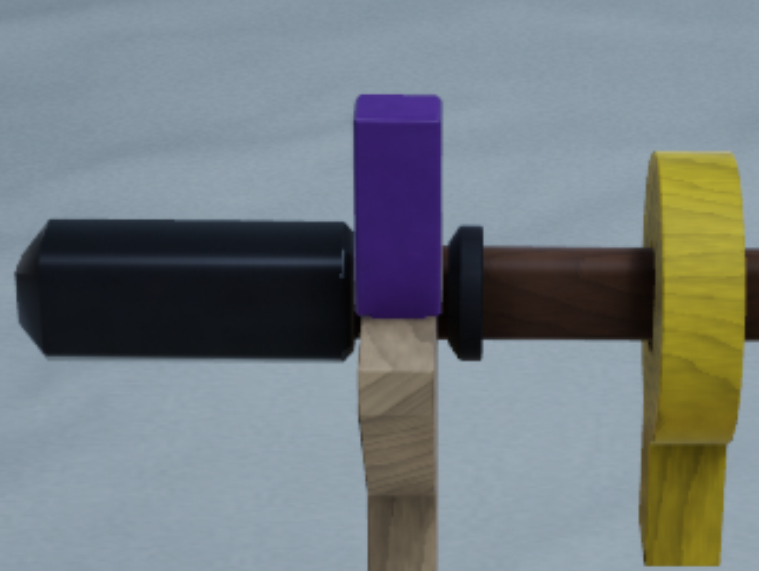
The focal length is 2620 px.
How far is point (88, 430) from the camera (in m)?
0.77
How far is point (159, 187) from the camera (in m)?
0.94
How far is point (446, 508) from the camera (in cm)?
73.9
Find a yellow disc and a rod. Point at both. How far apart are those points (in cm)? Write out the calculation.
Yellow disc: at (696, 237), depth ≈ 44.2 cm
Rod: at (104, 305), depth ≈ 45.1 cm
Offset across the image ≈ 10.2 cm
Depth offset = 45.1 - 44.2 = 0.9 cm
Distance = √(offset across the image² + depth offset²) = √(10.2² + 0.9²) = 10.2 cm
